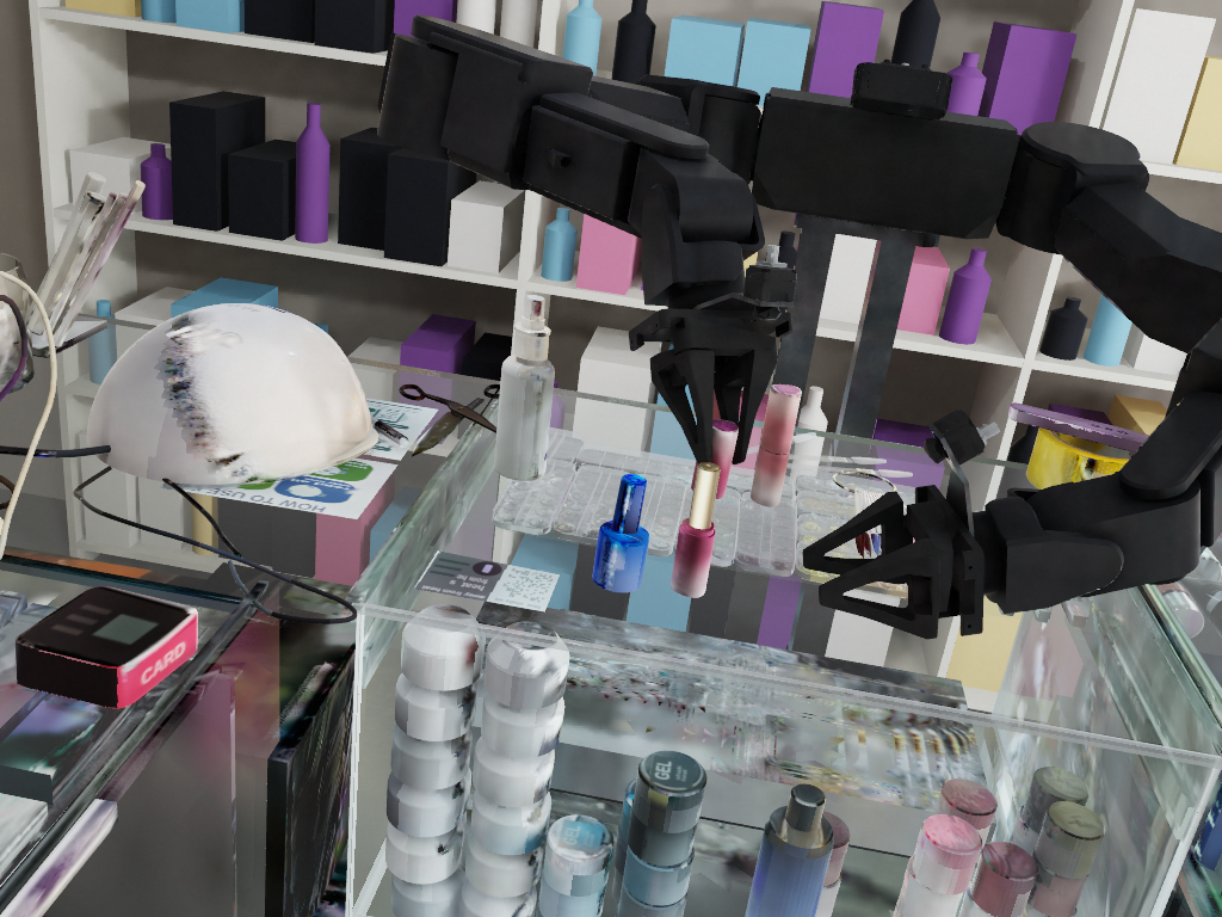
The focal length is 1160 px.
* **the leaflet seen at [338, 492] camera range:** 0.887 meters
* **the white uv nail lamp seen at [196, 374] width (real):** 0.204 meters
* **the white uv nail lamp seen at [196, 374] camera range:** 0.872 meters
